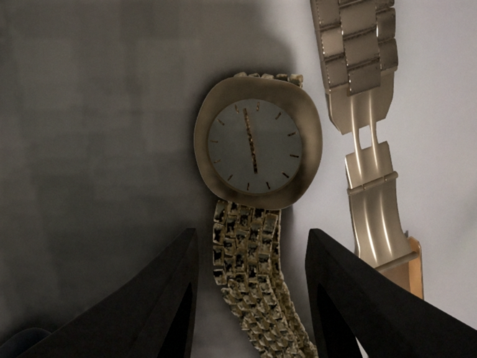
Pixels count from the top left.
Ignoring sideways offset, the spot at pixel [256, 0] is ahead of the fingertips along the gripper's axis by 2 centimetres.
Along the tool axis, the large gold watch seen at [348, 45] sits beyond the tool tip by 2 centimetres.
To point right at the large gold watch seen at [348, 45], I need to shift 3 centimetres right and 5 centimetres up.
